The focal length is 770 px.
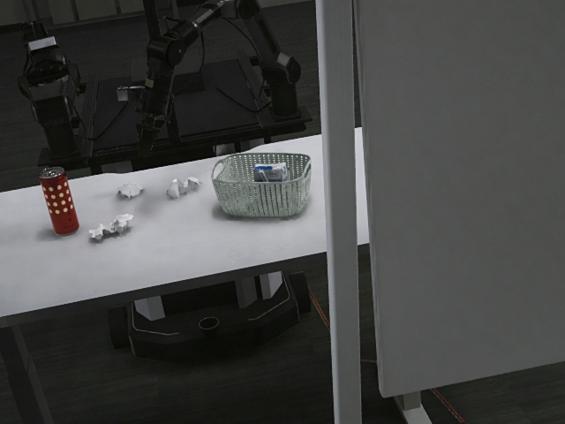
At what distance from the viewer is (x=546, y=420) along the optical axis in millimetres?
2093

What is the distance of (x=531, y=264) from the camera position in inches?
30.64

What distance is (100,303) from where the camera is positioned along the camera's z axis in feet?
4.927

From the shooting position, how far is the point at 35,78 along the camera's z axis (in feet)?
6.320

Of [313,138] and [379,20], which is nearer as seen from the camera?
[379,20]

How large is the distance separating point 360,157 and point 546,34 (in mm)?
1263

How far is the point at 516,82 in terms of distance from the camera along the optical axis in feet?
2.248

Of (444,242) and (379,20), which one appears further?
(444,242)

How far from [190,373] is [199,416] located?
206mm

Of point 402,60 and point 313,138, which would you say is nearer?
point 402,60

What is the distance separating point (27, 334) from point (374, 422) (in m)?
1.294

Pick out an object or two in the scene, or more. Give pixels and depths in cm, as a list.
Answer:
- red drink can (62, 193): 168.4 cm
- white crumpled tissue (122, 190): 187.1 cm
- green basket (239, 196): 167.8 cm

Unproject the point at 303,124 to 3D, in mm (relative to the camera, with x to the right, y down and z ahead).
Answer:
(58, -245, 2158)

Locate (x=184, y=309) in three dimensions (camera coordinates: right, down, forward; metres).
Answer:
(-0.315, 0.312, 2.472)

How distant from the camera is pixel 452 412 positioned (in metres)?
2.149

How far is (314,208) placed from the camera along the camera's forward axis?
1.722 metres

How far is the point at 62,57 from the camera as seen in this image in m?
2.223

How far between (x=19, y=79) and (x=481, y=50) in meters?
1.482
